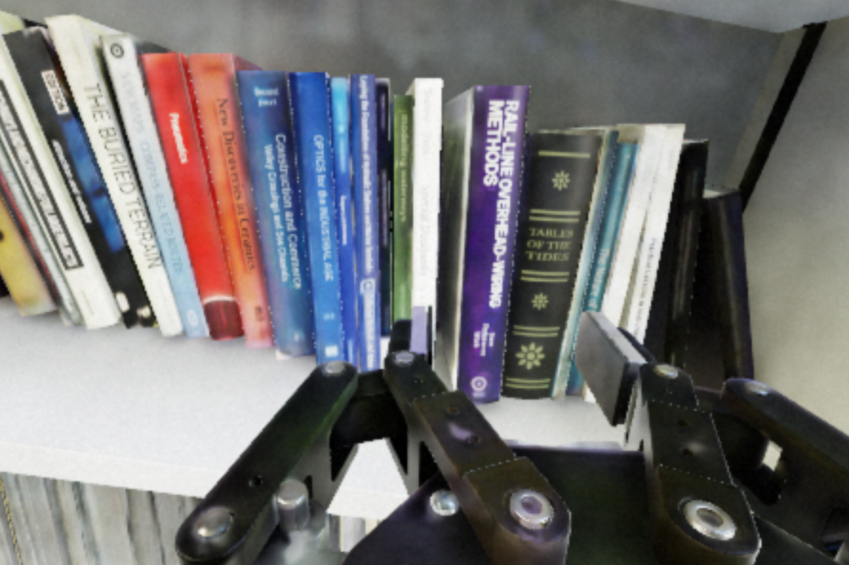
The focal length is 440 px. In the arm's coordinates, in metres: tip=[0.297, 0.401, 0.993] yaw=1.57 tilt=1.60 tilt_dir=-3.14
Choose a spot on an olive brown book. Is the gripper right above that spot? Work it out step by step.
Olive brown book: pixel (14, 257)
Spot straight below the gripper: below the picture
Gap right in the picture ≈ -0.344 m
Gap up in the picture ≈ 0.161 m
Picture right, in the arm's axes = (cos(yaw), sin(yaw)) = (cos(1.57), sin(1.57)) = (0.001, 1.000)
Picture up, in the arm's axes = (-sin(yaw), cos(yaw)) = (-1.000, 0.001)
Move = gap right * picture right + gap up * picture up = -0.344 * (0.001, 1.000) + 0.161 * (-1.000, 0.001) = (-0.161, -0.344) m
Goal = tip + move = (0.297, 0.401) + (-0.161, -0.344) = (0.136, 0.057) m
Distance to move = sqrt((-0.161)^2 + (-0.344)^2) = 0.380 m
Lined up (within 0.02 m)? 0.380 >= 0.02, so no
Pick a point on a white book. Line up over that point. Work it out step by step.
White book: pixel (427, 145)
Spot straight below the gripper: below the picture
Gap right in the picture ≈ -0.041 m
Gap up in the picture ≈ 0.172 m
Picture right, in the arm's axes = (cos(yaw), sin(yaw)) = (cos(1.57), sin(1.57)) = (0.001, 1.000)
Picture up, in the arm's axes = (-sin(yaw), cos(yaw)) = (-1.000, 0.001)
Move = gap right * picture right + gap up * picture up = -0.041 * (0.001, 1.000) + 0.172 * (-1.000, 0.001) = (-0.172, -0.041) m
Goal = tip + move = (0.297, 0.401) + (-0.172, -0.041) = (0.125, 0.360) m
Distance to move = sqrt((-0.172)^2 + (-0.041)^2) = 0.177 m
Lined up already (within 0.02 m)? 0.177 >= 0.02, so no
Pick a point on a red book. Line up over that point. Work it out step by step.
Red book: pixel (168, 78)
Spot straight below the gripper: below the picture
Gap right in the picture ≈ -0.232 m
Gap up in the picture ≈ 0.178 m
Picture right, in the arm's axes = (cos(yaw), sin(yaw)) = (cos(1.57), sin(1.57)) = (0.001, 1.000)
Picture up, in the arm's axes = (-sin(yaw), cos(yaw)) = (-1.000, 0.001)
Move = gap right * picture right + gap up * picture up = -0.232 * (0.001, 1.000) + 0.178 * (-1.000, 0.001) = (-0.178, -0.232) m
Goal = tip + move = (0.297, 0.401) + (-0.178, -0.232) = (0.119, 0.169) m
Distance to move = sqrt((-0.178)^2 + (-0.232)^2) = 0.292 m
Lined up already (within 0.02 m)? 0.292 >= 0.02, so no
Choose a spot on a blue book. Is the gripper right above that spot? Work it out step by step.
Blue book: pixel (316, 175)
Spot straight below the gripper: below the picture
Gap right in the picture ≈ -0.114 m
Gap up in the picture ≈ 0.162 m
Picture right, in the arm's axes = (cos(yaw), sin(yaw)) = (cos(1.57), sin(1.57)) = (0.001, 1.000)
Picture up, in the arm's axes = (-sin(yaw), cos(yaw)) = (-1.000, 0.001)
Move = gap right * picture right + gap up * picture up = -0.114 * (0.001, 1.000) + 0.162 * (-1.000, 0.001) = (-0.162, -0.114) m
Goal = tip + move = (0.297, 0.401) + (-0.162, -0.114) = (0.135, 0.287) m
Distance to move = sqrt((-0.162)^2 + (-0.114)^2) = 0.198 m
Lined up (within 0.02 m)? 0.198 >= 0.02, so no
